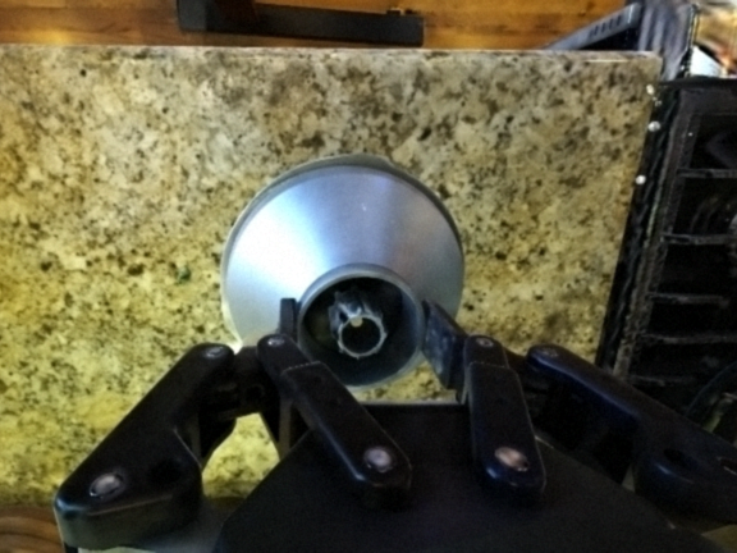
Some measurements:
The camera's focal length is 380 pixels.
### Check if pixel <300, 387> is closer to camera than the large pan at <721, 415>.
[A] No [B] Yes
B

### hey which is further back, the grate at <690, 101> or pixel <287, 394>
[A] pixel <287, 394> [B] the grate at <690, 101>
B

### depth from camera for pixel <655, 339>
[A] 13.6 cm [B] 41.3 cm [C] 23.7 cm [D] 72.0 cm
B

